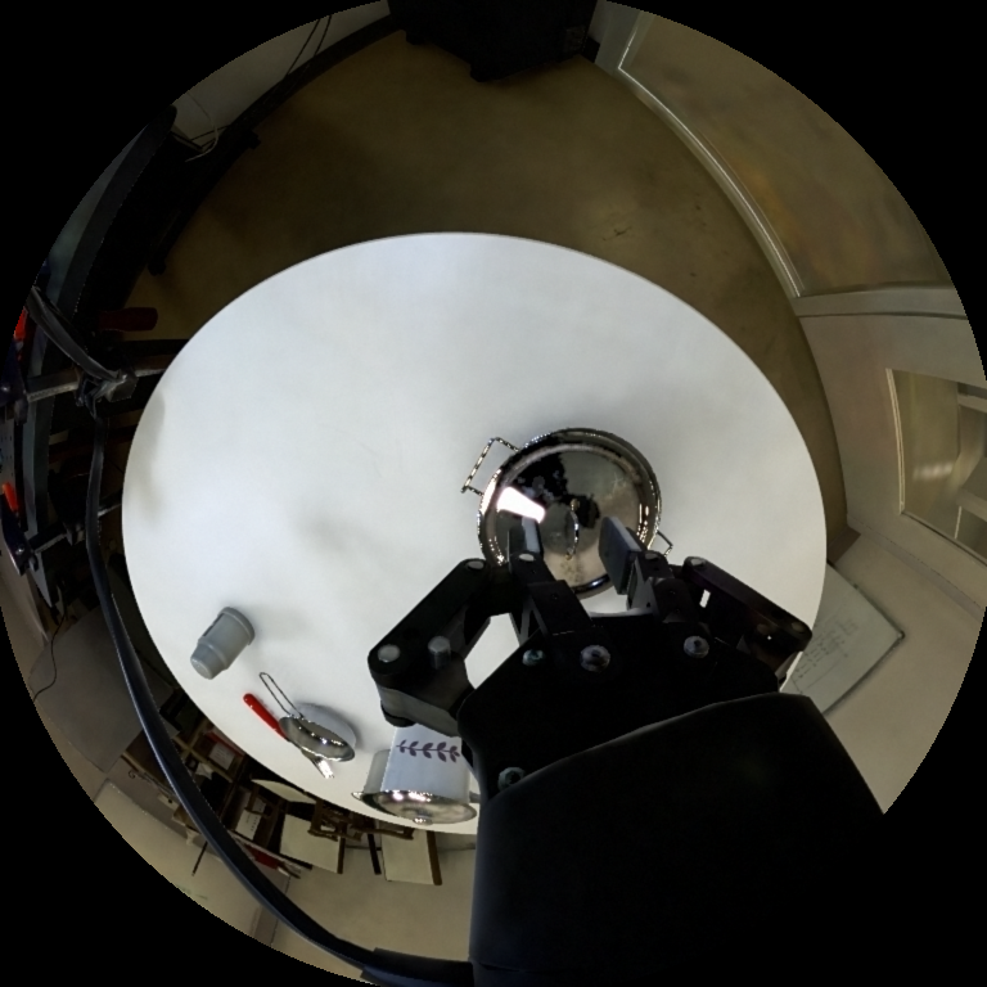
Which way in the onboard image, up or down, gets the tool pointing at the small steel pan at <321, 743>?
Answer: down
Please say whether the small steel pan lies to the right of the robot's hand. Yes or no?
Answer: no
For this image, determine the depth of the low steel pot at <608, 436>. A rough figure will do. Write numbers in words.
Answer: seventeen centimetres
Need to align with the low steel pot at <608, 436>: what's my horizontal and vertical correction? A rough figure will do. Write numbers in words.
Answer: right: two centimetres; up: five centimetres
